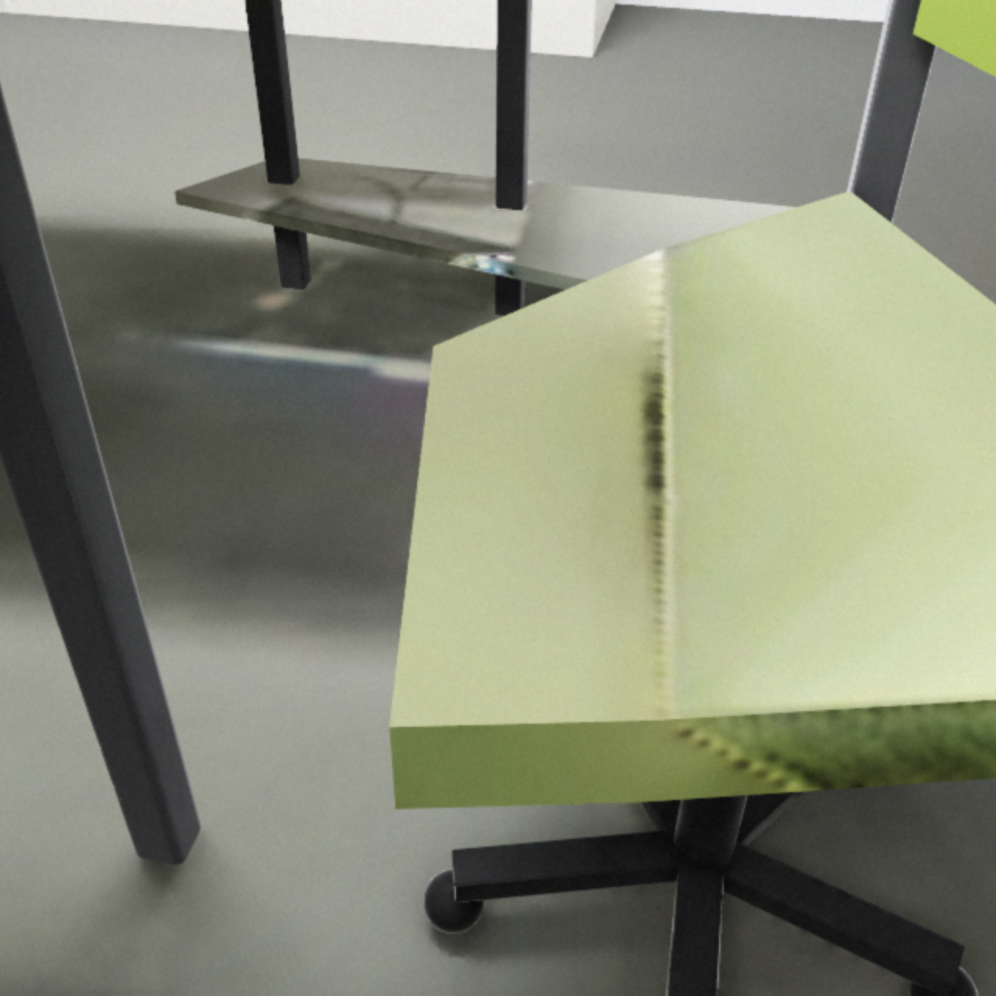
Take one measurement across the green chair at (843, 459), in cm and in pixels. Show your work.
Actual size ≈ 58.5 cm
Edges: (843, 192), (843, 948)
Apparent size = 948 - 192 = 756 px
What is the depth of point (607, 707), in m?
0.50
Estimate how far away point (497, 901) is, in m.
0.93
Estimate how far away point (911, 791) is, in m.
1.02
